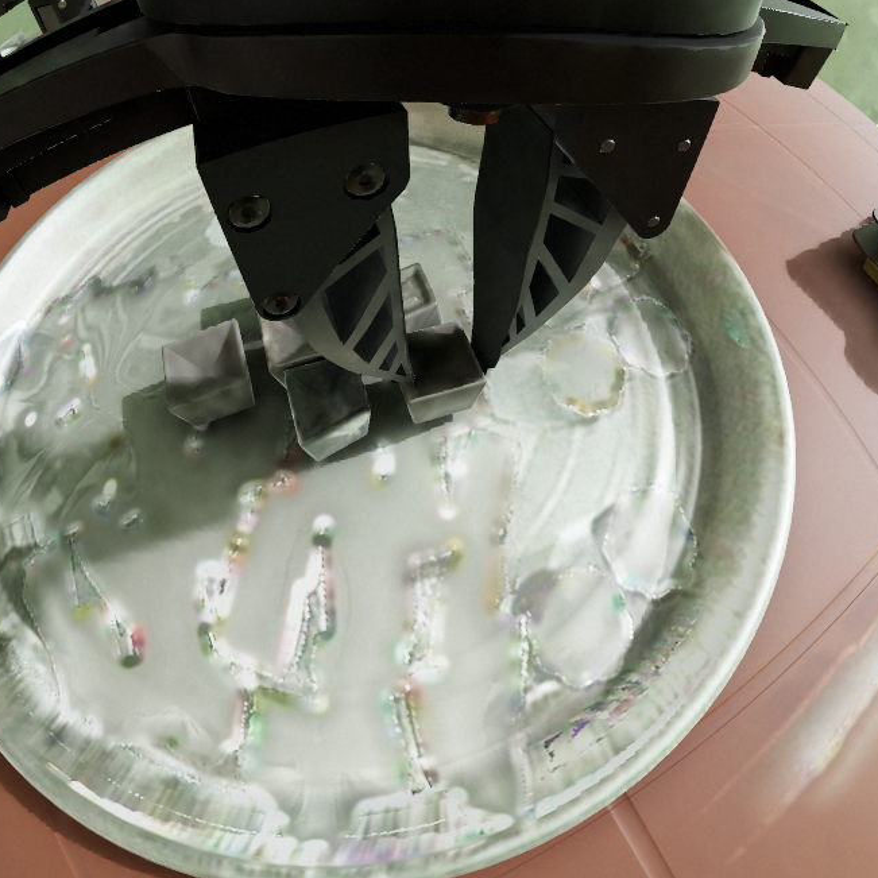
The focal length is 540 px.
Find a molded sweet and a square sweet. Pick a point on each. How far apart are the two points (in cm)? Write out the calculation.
Molded sweet: pixel (443, 356), depth ≈ 14.0 cm
Square sweet: pixel (313, 393), depth ≈ 14.1 cm
Difference across the image ≈ 3.6 cm
Depth difference = 14.1 − 14.0 = 0.1 cm
Distance = √(difference across the image² + depth difference²) = √(3.6² + 0.1²) = 3.6 cm
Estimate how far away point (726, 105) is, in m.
0.227
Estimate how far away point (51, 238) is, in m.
0.168
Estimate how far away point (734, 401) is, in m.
0.143
